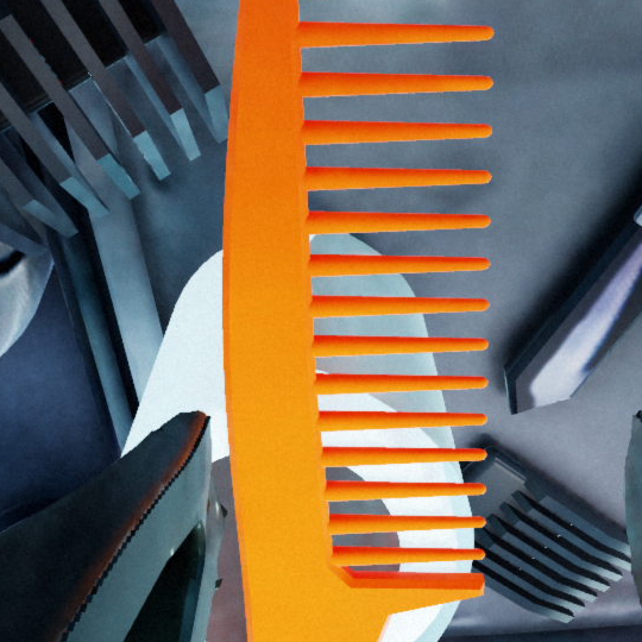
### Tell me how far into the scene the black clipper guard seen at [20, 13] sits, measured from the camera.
Approximately 14.4cm.

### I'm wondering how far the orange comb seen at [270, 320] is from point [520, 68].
Approximately 10.3cm.

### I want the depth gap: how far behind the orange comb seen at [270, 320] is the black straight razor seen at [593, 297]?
Approximately 8.3cm.

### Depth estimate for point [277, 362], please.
Approximately 14.0cm.

